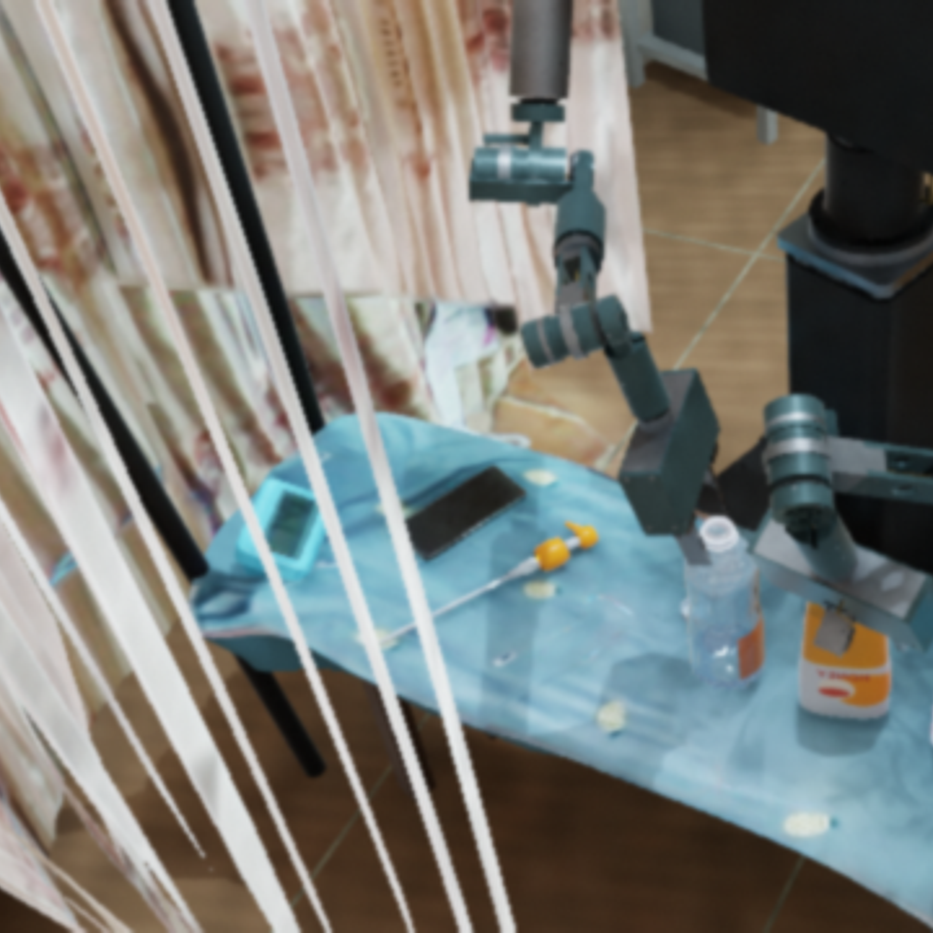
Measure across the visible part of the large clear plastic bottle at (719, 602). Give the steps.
Physical span ≈ 7.2 cm
Edge pixels: (689, 604), (759, 601)
Span in the image = √((759 − 689)² + (604 − 601)²) = 70 px
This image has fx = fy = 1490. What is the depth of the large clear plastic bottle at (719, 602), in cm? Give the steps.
Distance from the camera = focal length × physical span / span in the image = 1490 × 7.2 / 70 = 153.3 cm
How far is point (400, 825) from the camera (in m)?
2.156
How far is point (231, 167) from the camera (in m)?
1.814
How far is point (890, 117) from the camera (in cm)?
137.5
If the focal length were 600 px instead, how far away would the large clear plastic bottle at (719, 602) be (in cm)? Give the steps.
Distance from the camera = focal length × physical span / span in the image = 600 × 7.2 / 70 = 61.7 cm
